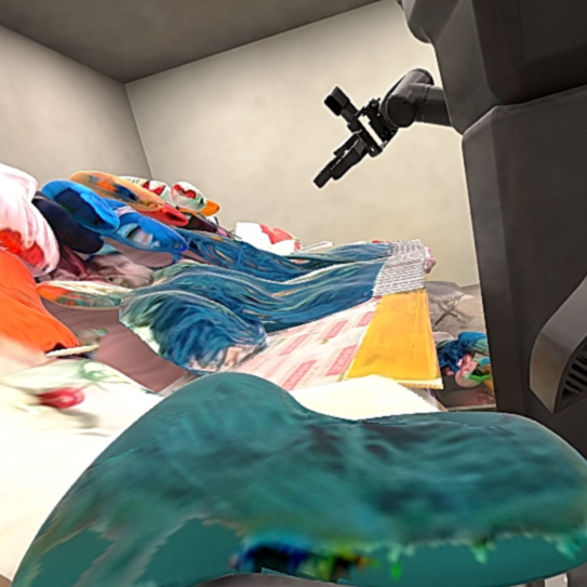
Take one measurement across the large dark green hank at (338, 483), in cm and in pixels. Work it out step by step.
Actual size: about 17.7 cm
Endpoints: (33, 538), (567, 442)
Apparent size = sqrt((567 - 33)^2 + (538 - 442)^2) = 543 px
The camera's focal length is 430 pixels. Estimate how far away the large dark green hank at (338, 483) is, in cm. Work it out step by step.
Distance = focal length * actual size / apparent size = 430 * 17.7 / 543 = 14.0 cm
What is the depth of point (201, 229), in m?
0.78
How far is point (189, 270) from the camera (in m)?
0.57
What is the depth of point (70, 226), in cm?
55.3
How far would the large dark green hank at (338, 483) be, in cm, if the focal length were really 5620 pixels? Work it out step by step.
Distance = focal length * actual size / apparent size = 5620 * 17.7 / 543 = 183.2 cm
